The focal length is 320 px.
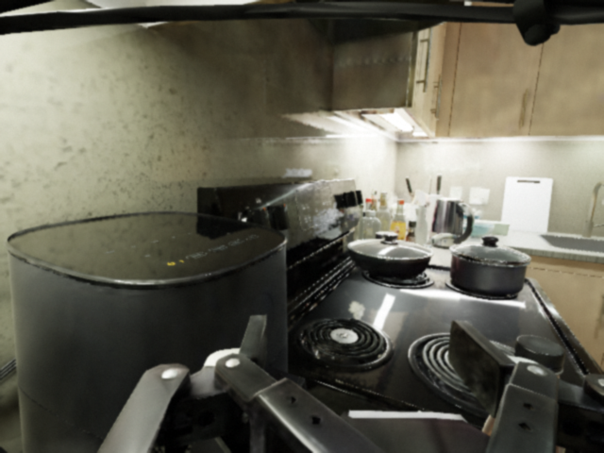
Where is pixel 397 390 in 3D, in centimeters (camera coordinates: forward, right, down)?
(48.1, 14.5, 24.9)

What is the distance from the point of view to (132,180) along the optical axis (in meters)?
0.498

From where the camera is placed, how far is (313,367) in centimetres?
53.2

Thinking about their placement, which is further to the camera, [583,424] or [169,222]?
[169,222]

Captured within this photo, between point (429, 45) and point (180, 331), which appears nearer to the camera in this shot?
point (180, 331)

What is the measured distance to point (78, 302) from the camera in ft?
0.817

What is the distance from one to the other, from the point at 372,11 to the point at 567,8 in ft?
0.152

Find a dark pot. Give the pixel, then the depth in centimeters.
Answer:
(506,281), 81.0 centimeters

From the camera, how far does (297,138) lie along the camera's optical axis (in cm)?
97.0

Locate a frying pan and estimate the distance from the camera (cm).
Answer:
(395, 271), 91.1 cm

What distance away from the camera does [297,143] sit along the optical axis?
38.35 inches

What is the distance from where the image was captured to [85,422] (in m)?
0.266

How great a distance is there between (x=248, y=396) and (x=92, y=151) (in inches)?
18.59

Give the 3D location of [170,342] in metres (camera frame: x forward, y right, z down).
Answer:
(0.252, -0.105, 0.092)

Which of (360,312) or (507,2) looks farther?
(360,312)

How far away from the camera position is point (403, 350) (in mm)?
587

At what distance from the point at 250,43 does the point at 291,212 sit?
0.395 meters

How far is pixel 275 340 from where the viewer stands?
375mm

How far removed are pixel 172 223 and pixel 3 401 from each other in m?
0.285
